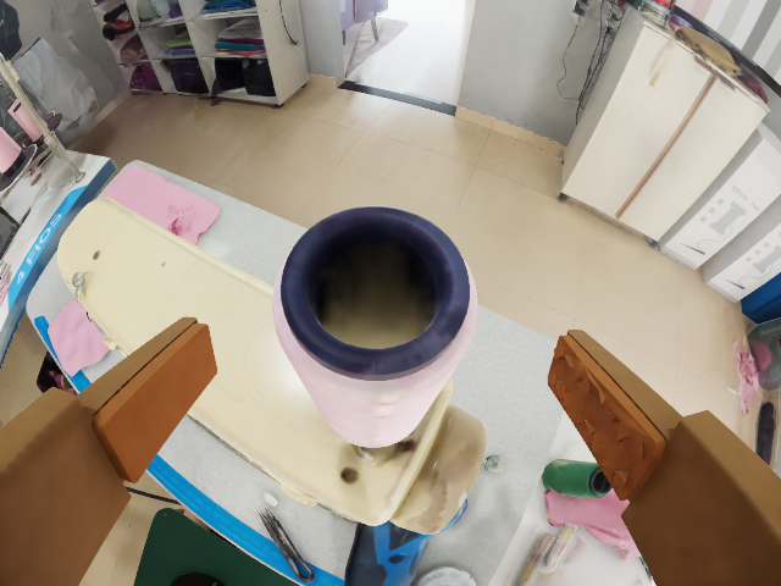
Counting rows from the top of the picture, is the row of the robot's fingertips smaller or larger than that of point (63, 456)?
The row number is smaller for the robot's fingertips.

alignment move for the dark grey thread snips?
It needs 12cm left and 30cm down.

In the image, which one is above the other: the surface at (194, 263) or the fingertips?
The surface at (194, 263) appears above the fingertips in the image.

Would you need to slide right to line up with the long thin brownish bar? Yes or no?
yes

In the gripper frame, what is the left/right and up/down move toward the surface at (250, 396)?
Move 7cm left and 7cm down to align with the surface at (250, 396).

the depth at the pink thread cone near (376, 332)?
That's 13cm.

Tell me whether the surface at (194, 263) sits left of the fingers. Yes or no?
yes

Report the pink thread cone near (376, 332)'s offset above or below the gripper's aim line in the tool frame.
The TCP, moving up or down in the tool frame to center on the pink thread cone near (376, 332), needs to go 2cm down.

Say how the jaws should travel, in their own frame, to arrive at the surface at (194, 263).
Measured from the fingertips in the end effector's frame, the surface at (194, 263) lies 12cm left, 1cm down and 13cm forward.

